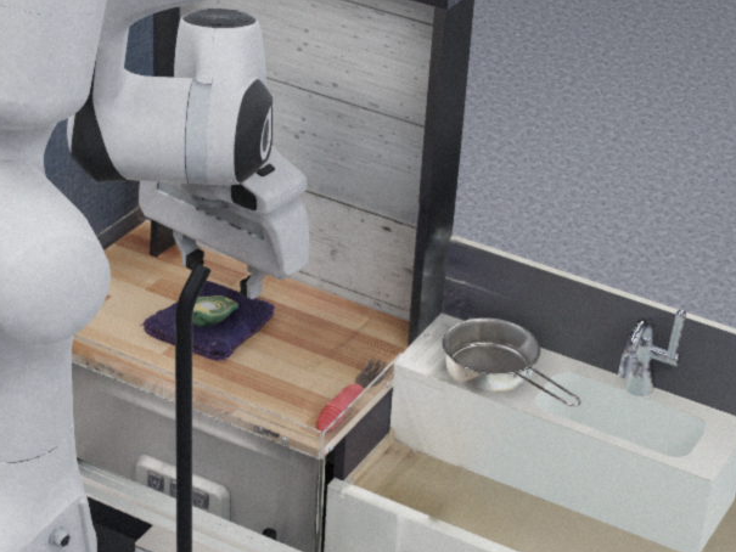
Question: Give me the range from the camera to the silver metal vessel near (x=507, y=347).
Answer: ~1.88 metres

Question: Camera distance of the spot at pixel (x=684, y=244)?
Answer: ~3.09 metres

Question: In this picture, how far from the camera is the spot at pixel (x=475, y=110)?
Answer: ~3.46 metres

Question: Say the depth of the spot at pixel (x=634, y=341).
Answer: ~1.76 metres

